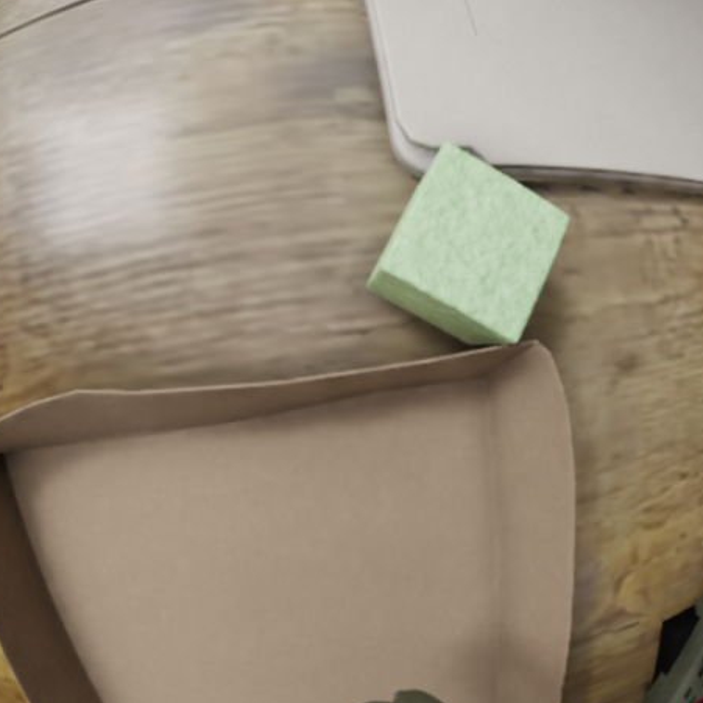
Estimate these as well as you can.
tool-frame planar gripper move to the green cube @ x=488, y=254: 4 cm to the right, 8 cm up
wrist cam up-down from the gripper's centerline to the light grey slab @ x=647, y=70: 16 cm up
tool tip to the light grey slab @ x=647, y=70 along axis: 5 cm
